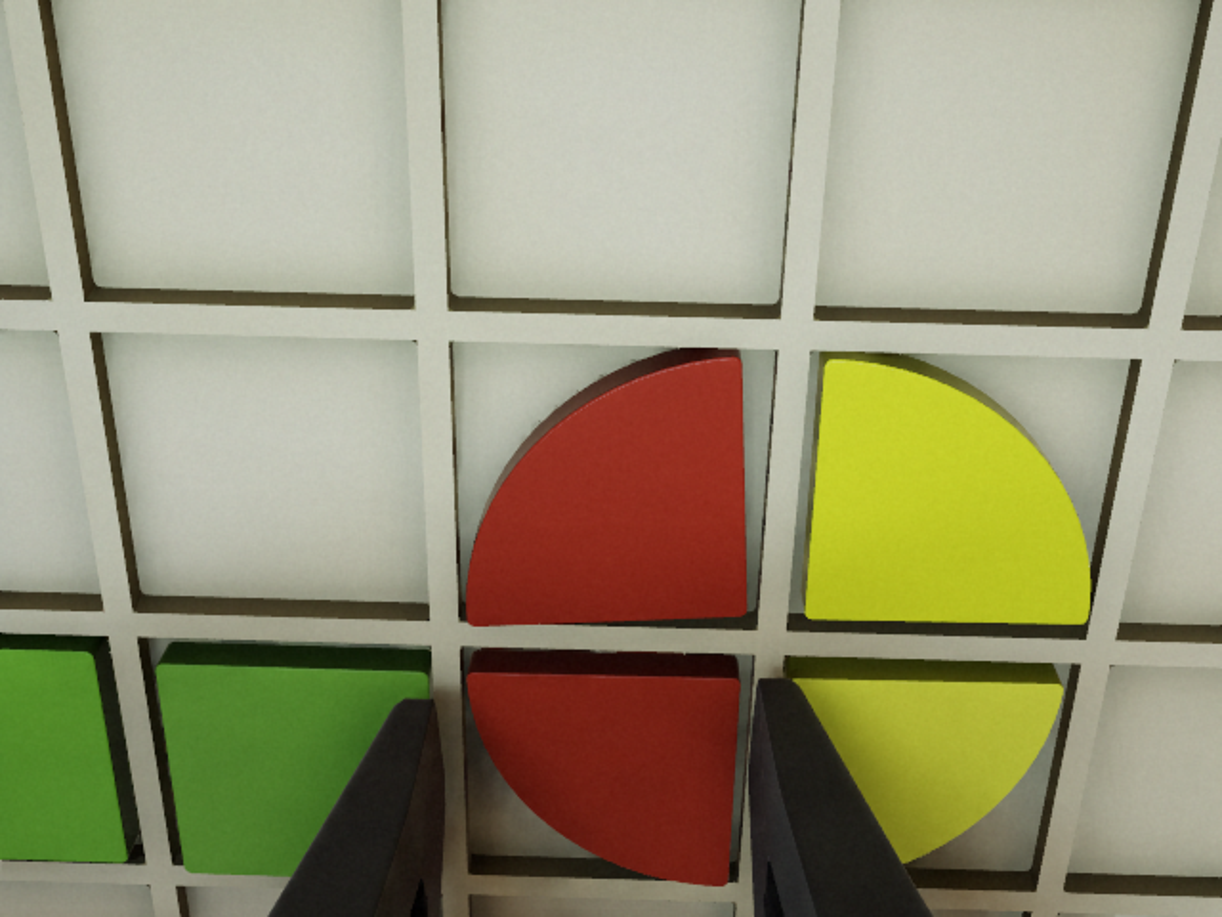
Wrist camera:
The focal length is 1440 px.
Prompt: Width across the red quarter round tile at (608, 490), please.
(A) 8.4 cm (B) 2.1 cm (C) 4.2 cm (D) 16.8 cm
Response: (B)

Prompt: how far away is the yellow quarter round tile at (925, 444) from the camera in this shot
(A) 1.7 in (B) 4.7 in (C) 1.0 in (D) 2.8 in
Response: (B)

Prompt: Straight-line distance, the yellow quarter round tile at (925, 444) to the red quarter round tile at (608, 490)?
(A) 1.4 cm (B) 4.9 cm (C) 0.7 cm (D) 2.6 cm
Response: (D)

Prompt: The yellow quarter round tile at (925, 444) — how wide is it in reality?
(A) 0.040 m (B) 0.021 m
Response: (B)

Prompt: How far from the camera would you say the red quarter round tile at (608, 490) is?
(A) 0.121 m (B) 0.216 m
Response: (A)

